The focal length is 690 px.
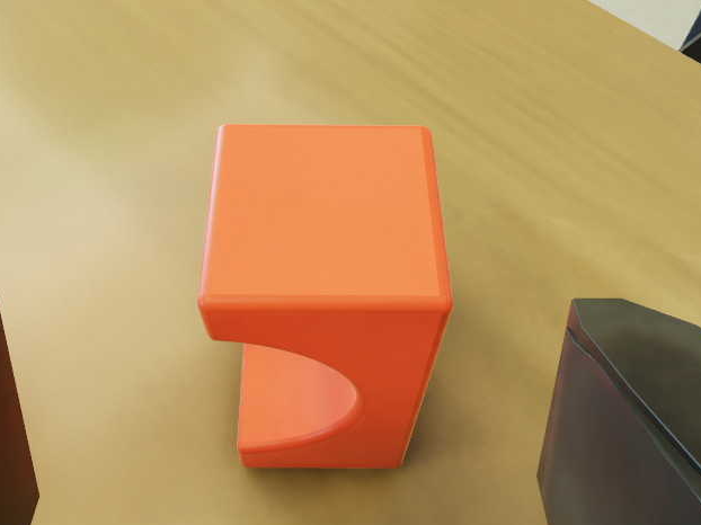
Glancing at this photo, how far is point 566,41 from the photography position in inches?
7.93

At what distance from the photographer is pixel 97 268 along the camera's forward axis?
0.150m

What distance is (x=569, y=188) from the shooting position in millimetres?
169

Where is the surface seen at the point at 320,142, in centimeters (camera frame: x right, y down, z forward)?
(-0.4, -1.6, 9.3)

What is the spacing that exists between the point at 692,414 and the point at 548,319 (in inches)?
3.95

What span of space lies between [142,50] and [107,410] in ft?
0.352

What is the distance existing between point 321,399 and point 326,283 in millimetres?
42

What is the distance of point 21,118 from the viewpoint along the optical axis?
175 millimetres

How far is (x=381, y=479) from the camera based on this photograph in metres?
0.127

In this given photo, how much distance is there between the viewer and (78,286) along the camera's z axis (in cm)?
14.7

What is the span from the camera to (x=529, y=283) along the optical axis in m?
0.153

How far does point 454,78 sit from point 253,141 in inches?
4.38

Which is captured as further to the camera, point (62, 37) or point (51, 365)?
point (62, 37)

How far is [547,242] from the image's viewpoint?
0.160 m

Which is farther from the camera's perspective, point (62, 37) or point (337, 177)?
point (62, 37)

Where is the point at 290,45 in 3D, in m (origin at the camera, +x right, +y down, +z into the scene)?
(-0.017, -0.061, 0.195)

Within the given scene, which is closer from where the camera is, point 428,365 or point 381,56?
point 428,365
